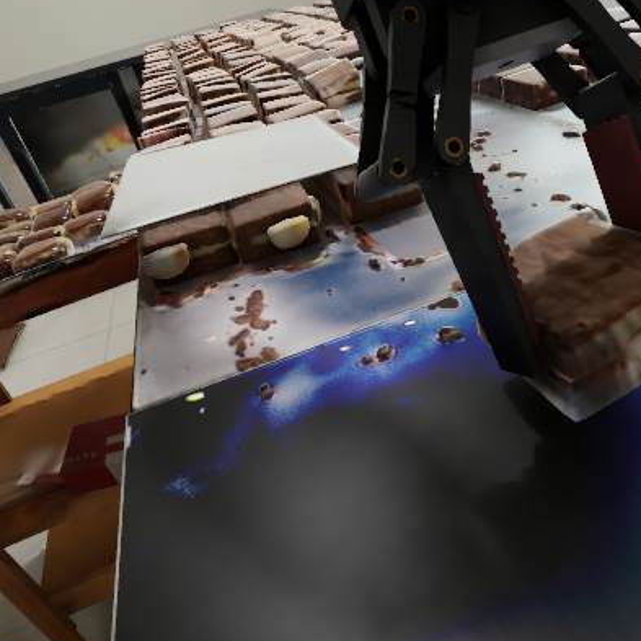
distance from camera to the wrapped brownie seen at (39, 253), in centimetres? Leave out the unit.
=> 74.2
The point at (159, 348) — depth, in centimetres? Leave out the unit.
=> 32.7
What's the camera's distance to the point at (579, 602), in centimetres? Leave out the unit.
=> 15.7
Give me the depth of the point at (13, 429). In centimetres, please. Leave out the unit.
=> 110.5
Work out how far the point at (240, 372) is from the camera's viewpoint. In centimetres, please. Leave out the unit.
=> 28.9
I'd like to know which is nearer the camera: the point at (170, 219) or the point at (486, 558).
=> point at (486, 558)
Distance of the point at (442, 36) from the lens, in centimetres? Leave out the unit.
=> 16.6
